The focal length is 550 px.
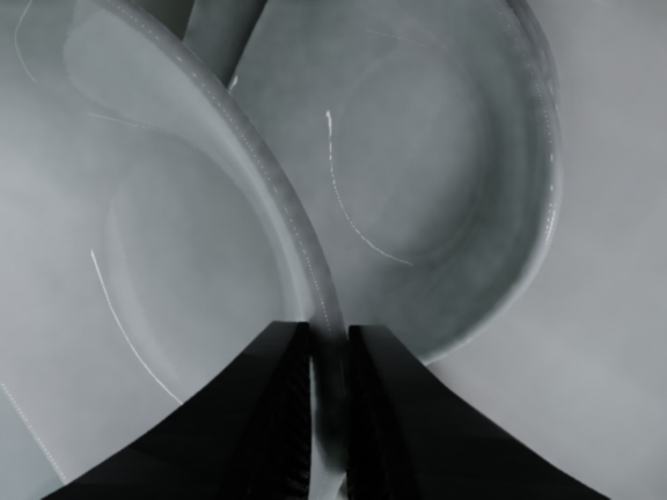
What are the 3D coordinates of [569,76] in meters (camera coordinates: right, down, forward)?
(0.072, -0.053, 0.169)

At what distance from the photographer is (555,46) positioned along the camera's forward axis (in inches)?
6.60

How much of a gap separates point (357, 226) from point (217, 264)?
0.084m

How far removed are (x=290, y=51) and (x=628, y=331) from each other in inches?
6.00

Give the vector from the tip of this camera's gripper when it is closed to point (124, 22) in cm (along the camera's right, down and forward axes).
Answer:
(-3.3, -5.8, 0.3)

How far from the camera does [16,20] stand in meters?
0.108

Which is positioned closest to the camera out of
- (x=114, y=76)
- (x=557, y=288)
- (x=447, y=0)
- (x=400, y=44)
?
(x=114, y=76)

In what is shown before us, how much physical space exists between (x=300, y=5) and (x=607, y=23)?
93 millimetres

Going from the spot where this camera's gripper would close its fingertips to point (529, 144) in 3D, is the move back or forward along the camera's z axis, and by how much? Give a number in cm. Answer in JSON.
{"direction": "forward", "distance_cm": 3.9}

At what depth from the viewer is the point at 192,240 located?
13.0 cm

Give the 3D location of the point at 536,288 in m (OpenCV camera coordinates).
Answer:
(0.075, 0.014, 0.203)

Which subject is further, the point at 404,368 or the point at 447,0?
the point at 447,0

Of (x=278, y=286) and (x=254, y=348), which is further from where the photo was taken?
(x=278, y=286)

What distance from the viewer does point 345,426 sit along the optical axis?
3.07 inches

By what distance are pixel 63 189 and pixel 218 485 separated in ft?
0.427

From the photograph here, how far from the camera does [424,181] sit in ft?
0.580

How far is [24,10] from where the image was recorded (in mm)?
105

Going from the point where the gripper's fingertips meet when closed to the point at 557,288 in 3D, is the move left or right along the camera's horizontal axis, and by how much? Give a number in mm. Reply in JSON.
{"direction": "right", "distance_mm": 81}

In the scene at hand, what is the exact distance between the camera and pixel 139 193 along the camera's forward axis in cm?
13.8

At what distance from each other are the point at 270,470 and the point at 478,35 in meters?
0.122

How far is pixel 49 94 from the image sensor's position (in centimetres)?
12.6

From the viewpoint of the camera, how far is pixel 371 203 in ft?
0.643

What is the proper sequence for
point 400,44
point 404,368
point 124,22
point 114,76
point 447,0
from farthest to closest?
1. point 400,44
2. point 447,0
3. point 114,76
4. point 124,22
5. point 404,368

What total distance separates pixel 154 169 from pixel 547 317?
0.490 ft

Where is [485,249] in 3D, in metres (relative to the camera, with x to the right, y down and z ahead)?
(0.042, 0.000, 0.153)

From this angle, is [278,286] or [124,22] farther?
[278,286]

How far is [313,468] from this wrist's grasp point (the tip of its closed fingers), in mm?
14
